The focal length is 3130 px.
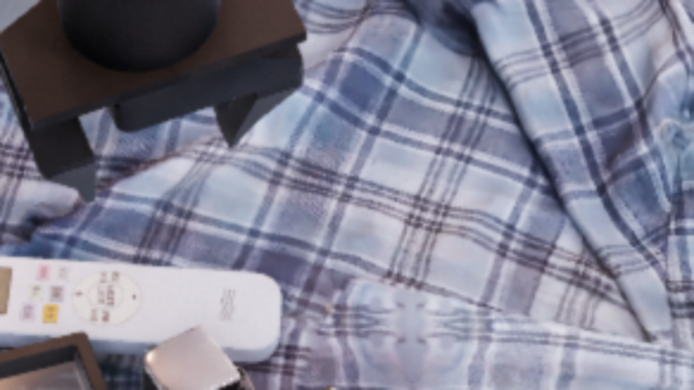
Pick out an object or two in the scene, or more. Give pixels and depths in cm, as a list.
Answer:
- small silver black block [188, 365]: 128.2 cm

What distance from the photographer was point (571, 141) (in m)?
1.42

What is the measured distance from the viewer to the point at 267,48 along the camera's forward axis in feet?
3.61

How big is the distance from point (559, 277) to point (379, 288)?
8.0 cm

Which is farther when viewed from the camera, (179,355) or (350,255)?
(350,255)

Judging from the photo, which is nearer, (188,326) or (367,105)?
(188,326)

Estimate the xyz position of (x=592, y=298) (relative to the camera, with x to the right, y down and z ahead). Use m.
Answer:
(0.107, 0.045, 1.374)

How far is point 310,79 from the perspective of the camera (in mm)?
1414

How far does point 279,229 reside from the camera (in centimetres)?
138.5

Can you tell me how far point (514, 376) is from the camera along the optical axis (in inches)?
52.90

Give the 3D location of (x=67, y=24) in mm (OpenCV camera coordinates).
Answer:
(-97, -59, 1089)

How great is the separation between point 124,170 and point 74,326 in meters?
0.10

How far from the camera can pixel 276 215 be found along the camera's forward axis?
4.561ft

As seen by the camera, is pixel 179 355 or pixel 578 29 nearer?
pixel 179 355

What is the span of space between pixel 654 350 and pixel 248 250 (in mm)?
182

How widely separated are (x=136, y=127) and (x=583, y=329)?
32.0 cm

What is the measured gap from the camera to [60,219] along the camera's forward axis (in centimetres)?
137.0

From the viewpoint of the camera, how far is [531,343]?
1356 millimetres
